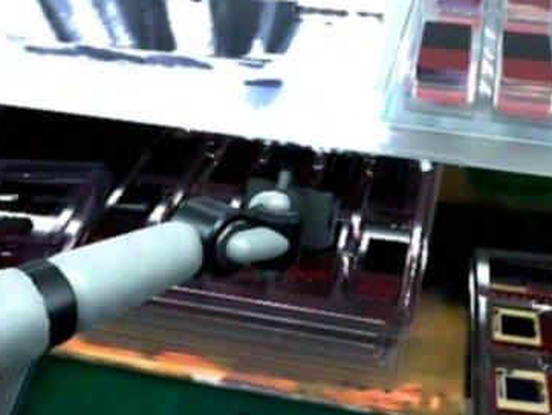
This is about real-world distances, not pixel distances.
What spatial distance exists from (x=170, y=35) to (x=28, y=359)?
35.2 cm

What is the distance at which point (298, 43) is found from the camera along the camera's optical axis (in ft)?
2.168

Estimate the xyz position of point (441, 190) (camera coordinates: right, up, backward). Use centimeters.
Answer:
(29.3, 3.0, -109.8)

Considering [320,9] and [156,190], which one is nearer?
[320,9]

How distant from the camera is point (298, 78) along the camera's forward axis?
2.111 feet

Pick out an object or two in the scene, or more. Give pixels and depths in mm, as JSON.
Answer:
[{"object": "white box", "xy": [360, 3], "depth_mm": 684}]

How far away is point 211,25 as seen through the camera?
0.704m

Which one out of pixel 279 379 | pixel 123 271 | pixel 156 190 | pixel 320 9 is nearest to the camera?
pixel 123 271

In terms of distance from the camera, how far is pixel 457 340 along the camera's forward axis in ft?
2.923

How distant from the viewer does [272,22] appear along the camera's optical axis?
702 millimetres

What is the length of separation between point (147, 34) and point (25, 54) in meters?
0.129

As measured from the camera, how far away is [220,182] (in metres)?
0.949

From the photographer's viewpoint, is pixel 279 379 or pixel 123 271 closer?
pixel 123 271

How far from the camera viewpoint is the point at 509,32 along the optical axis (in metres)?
0.620

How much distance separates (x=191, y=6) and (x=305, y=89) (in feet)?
0.619

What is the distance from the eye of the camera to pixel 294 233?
0.622m

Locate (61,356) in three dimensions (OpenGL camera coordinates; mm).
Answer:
(-281, -195, -965)

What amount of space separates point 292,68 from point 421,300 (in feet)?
1.523
